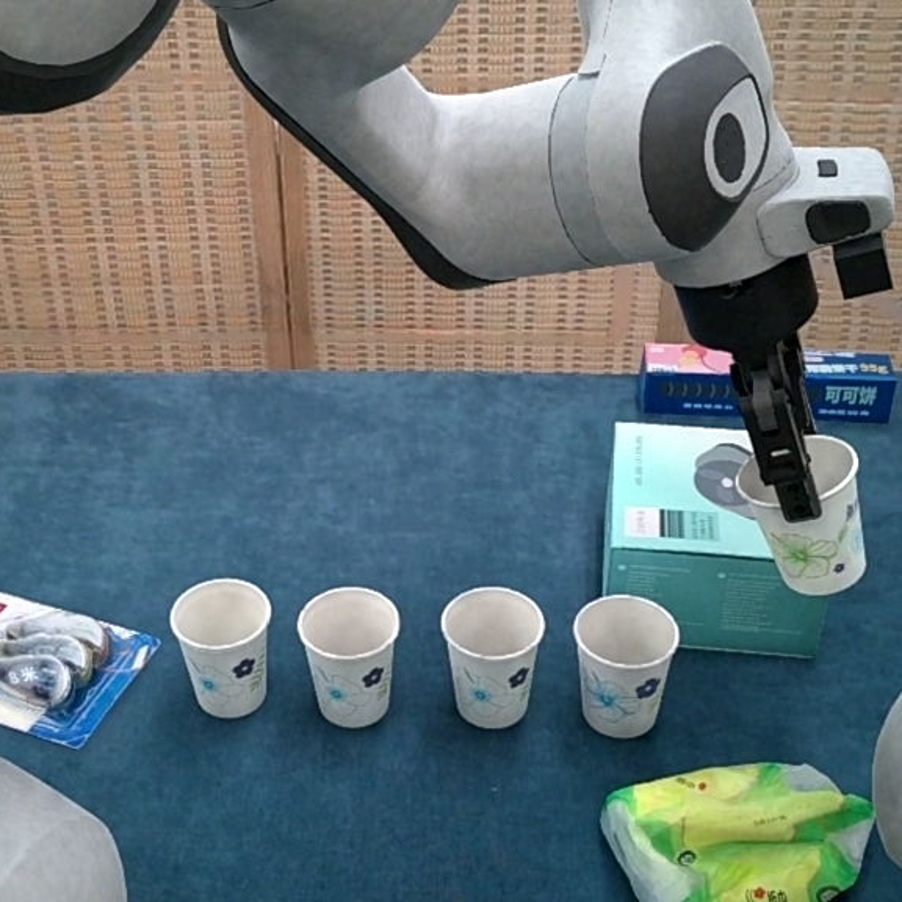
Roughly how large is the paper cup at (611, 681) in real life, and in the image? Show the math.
True size ≈ 10.0 cm
Opposite edges: (597, 729), (637, 596)
Apparent size = √((637 - 597)² + (729 - 596)²) = 139 px
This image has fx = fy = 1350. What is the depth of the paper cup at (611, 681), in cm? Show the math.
Depth = focal length · true size / apparent size = 1350 · 10.0 / 139 = 97.1 cm
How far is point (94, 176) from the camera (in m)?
1.68
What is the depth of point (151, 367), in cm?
183.5
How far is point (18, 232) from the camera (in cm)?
172.9
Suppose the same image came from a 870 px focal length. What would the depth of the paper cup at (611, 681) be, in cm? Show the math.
Depth = focal length · true size / apparent size = 870 · 10.0 / 139 = 62.6 cm
